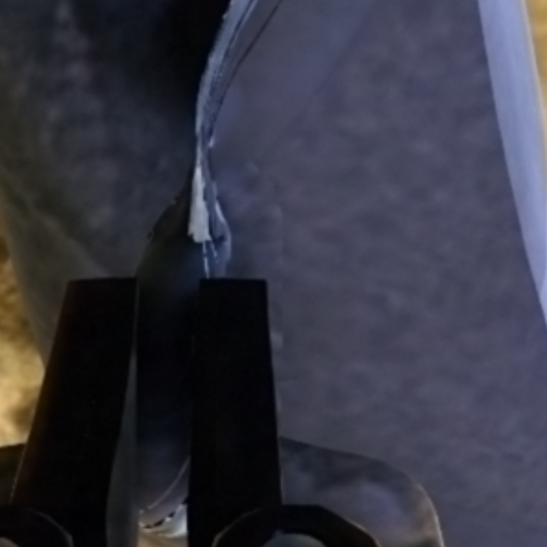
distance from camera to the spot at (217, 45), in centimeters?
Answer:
10.7 cm
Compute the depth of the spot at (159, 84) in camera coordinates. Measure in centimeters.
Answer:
14.9 cm
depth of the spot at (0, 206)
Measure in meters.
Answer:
0.154 m
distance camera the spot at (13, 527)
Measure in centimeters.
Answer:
7.0 cm
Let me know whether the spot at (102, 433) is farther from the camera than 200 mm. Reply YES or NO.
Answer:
NO
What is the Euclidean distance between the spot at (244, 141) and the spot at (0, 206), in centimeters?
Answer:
5.6 cm
